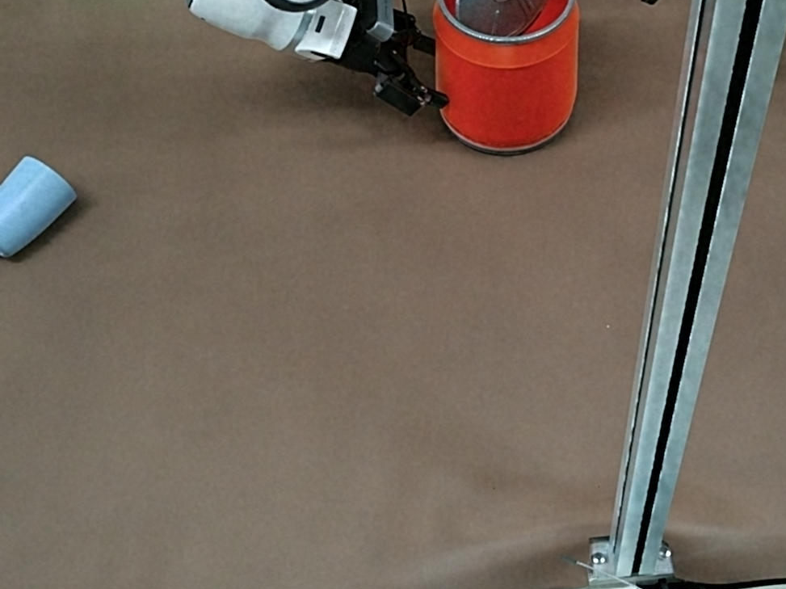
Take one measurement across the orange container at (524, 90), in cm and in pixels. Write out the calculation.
Real size: about 16.8 cm
Endpoints: (446, 93), (576, 89)
Size in pixels = sqrt((576 - 446)^2 + (93 - 89)^2) = 130 px
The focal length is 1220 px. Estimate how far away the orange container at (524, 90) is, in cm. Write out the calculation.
Distance from the camera = focal length * real size / size in pixels = 1220 * 16.8 / 130 = 157.7 cm
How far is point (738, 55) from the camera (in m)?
0.63
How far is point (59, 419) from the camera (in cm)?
135.1
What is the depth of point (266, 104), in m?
1.64
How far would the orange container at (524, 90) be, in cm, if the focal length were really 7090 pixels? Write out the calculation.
Distance from the camera = focal length * real size / size in pixels = 7090 * 16.8 / 130 = 916.2 cm
